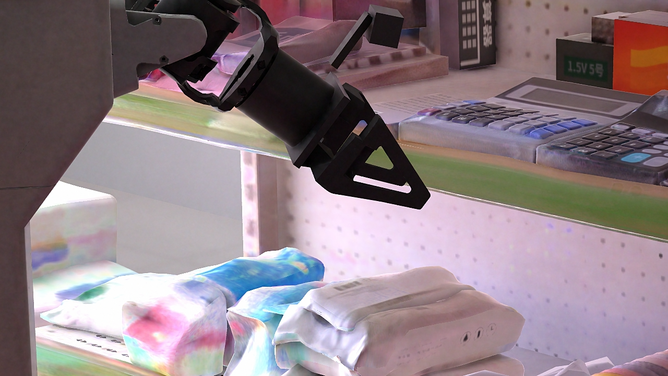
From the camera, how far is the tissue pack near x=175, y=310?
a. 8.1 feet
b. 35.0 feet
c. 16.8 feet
a.

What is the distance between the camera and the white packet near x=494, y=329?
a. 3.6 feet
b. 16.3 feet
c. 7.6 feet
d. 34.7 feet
c.

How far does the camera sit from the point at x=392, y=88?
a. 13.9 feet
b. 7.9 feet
b.

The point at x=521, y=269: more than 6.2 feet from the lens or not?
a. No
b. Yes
b.

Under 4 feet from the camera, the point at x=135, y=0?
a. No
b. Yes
a.

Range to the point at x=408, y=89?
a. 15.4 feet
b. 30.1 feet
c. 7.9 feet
c.

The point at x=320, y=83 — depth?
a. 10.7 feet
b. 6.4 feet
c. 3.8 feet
b.

